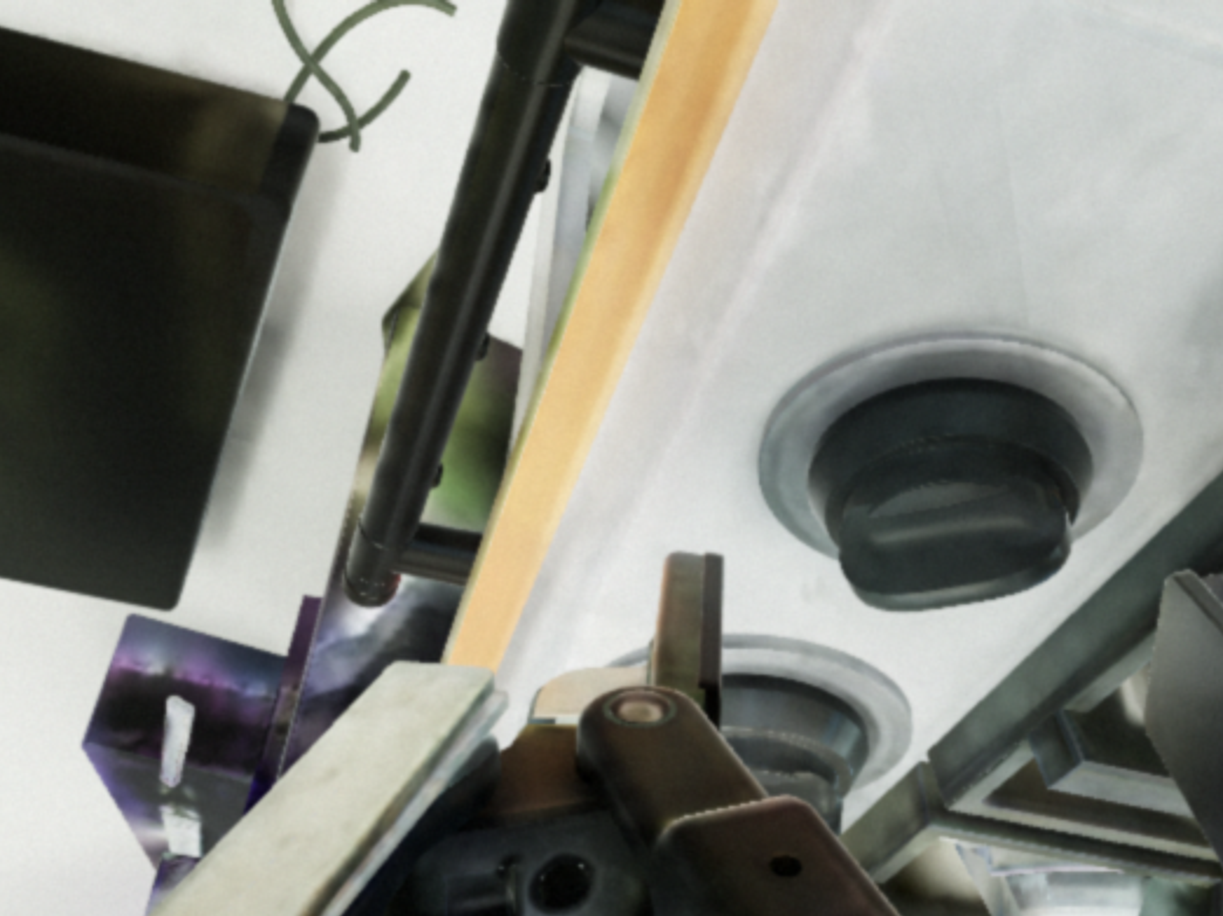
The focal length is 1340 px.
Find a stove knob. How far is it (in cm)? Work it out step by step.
Pixel: (1001, 486)
Endpoints: (818, 518), (1093, 462)
Size in the image = √((1093 - 818)² + (518 - 462)²) = 281 px
Real size ≈ 3.5 cm
Depth = focal length × real size / size in the image = 1340 × 3.5 / 281 = 16.7 cm
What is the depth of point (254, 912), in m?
0.09
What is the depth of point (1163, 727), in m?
0.16
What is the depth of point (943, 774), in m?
0.24
